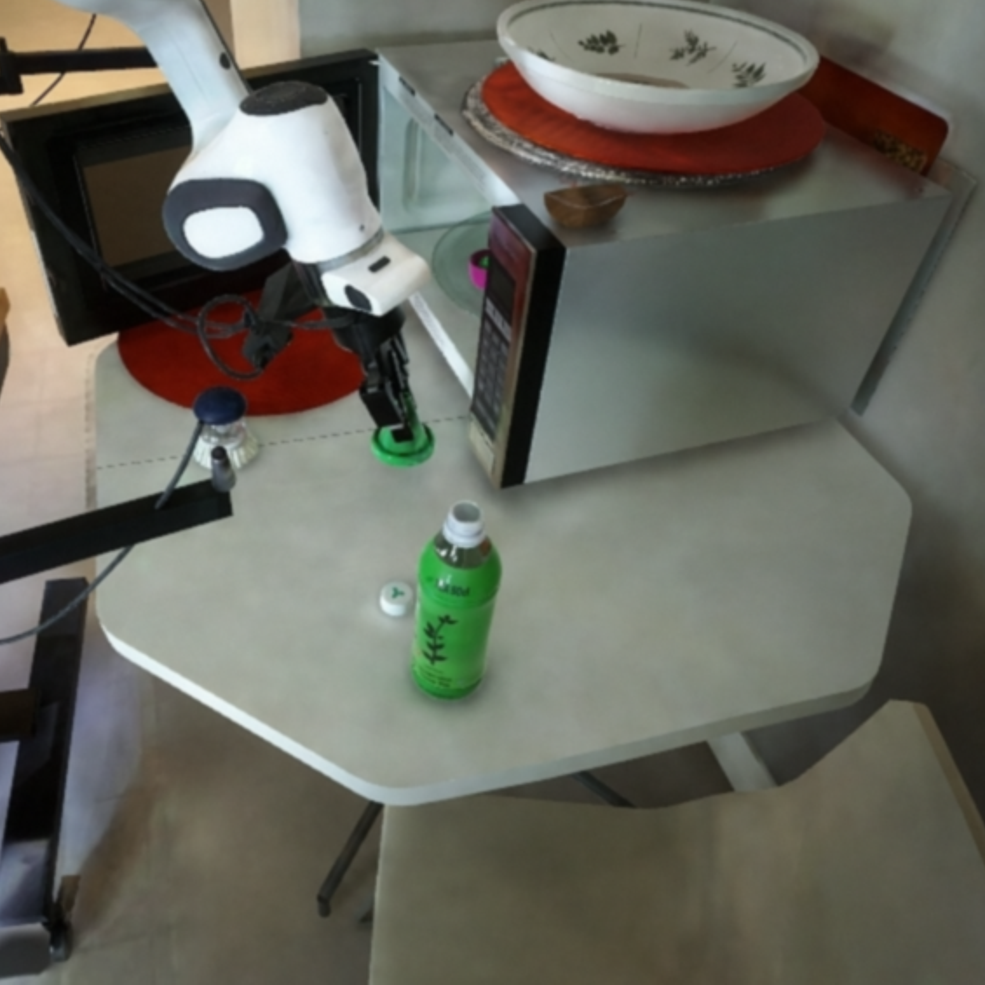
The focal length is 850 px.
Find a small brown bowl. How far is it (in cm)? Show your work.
Position in the image: (595, 203)
Edge pixels: (547, 211), (625, 201)
Size in the image = sqrt((625 - 547)**2 + (211 - 201)**2) = 79 px
Actual size ~ 7.1 cm
Depth = focal length * actual size / size in the image = 850 * 7.1 / 79 = 76.4 cm
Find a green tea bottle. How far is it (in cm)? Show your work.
Position in the image: (455, 661)
Edge pixels: (416, 597), (495, 603)
Size in the image = sqrt((495 - 416)**2 + (603 - 597)**2) = 79 px
Actual size ~ 6.1 cm
Depth = focal length * actual size / size in the image = 850 * 6.1 / 79 = 65.6 cm
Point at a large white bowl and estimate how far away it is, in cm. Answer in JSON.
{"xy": [642, 39], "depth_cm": 102.5}
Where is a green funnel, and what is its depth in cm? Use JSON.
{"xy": [400, 454], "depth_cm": 91.4}
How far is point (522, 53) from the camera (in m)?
0.84
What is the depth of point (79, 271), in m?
1.03
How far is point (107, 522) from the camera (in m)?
0.55
